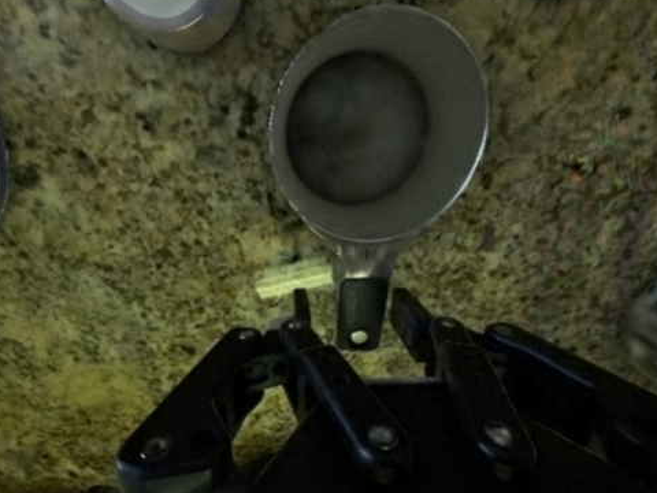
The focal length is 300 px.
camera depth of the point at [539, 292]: 22.3 cm.
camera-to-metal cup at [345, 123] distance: 16.0 cm.
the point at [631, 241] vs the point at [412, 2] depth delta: 6.9 cm.
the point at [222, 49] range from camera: 14.1 cm.
